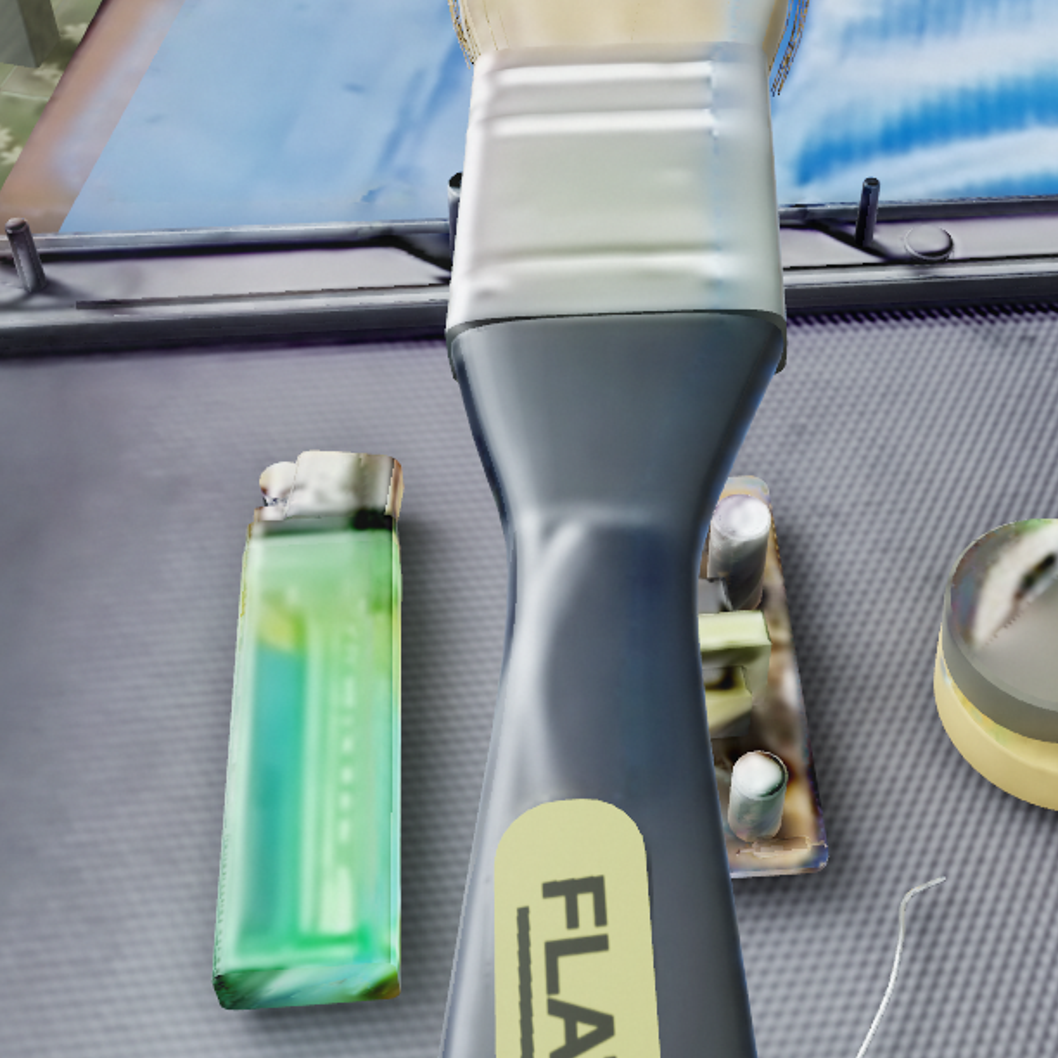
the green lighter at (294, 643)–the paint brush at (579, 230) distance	132 millimetres
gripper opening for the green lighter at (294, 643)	23 millimetres
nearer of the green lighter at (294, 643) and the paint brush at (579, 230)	The paint brush
